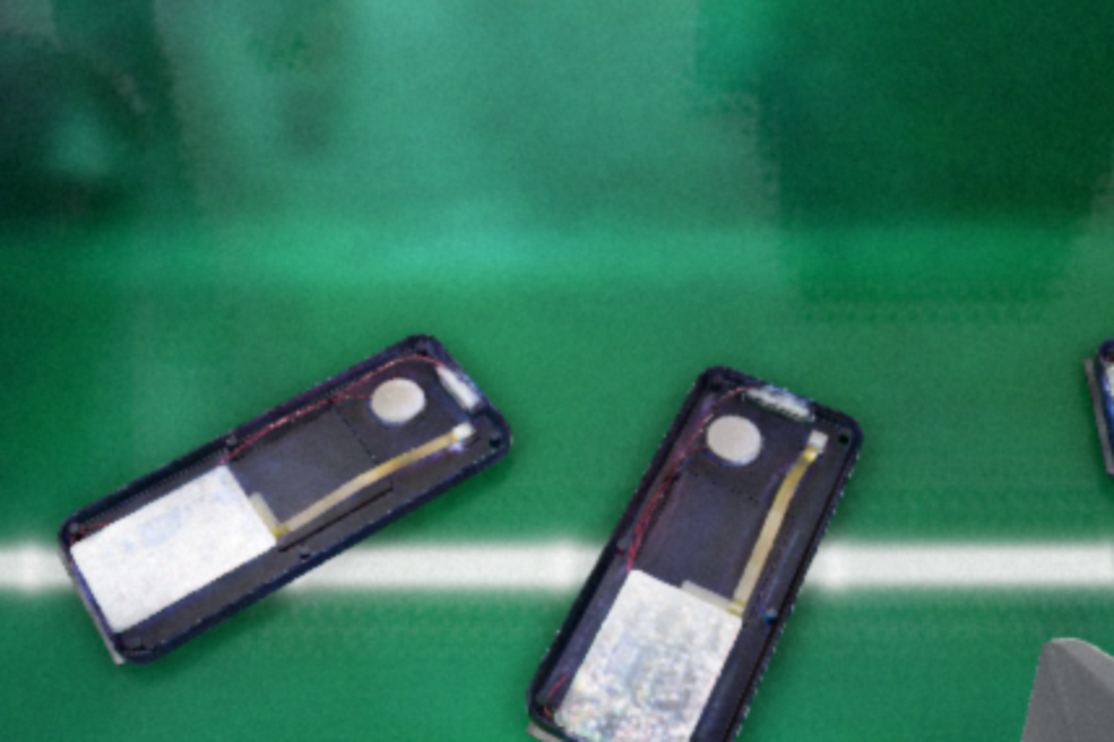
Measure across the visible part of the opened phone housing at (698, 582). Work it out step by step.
True size ≈ 5.5 cm
Edge pixels: (606, 542), (785, 621)
Size in the image = sqrt((785 - 606)^2 + (621 - 542)^2) = 196 px
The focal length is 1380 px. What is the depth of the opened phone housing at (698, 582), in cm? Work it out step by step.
Distance from the camera = focal length * true size / size in the image = 1380 * 5.5 / 196 = 38.7 cm
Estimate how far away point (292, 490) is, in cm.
42.6
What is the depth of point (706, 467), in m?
0.430
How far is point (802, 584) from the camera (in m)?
0.408
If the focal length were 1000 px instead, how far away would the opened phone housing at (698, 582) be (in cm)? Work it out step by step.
Distance from the camera = focal length * true size / size in the image = 1000 * 5.5 / 196 = 28.1 cm
